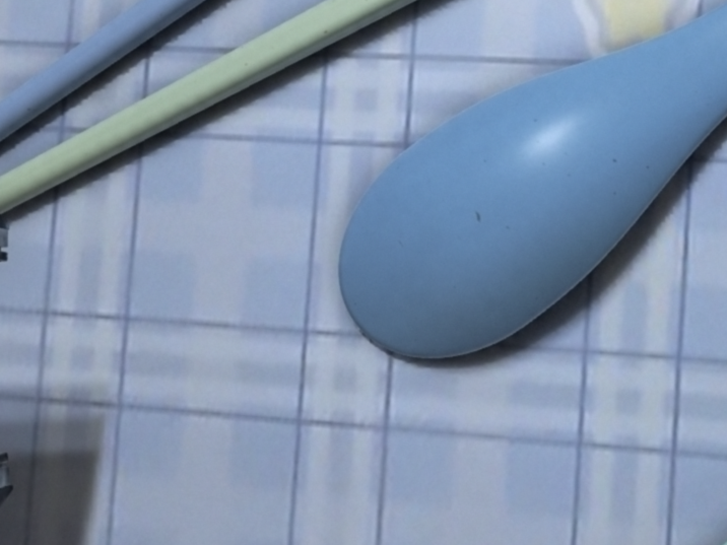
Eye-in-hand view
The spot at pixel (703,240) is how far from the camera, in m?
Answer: The spot at pixel (703,240) sits about 0.193 m away.
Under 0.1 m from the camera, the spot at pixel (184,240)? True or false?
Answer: False.
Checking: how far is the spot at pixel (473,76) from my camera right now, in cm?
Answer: The spot at pixel (473,76) sits about 20.3 cm away.
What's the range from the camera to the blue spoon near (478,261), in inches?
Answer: The blue spoon near (478,261) sits about 7.2 in away.
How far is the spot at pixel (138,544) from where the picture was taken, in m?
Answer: It's about 0.209 m away.
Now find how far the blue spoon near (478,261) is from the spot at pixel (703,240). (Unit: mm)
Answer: Around 43 mm.
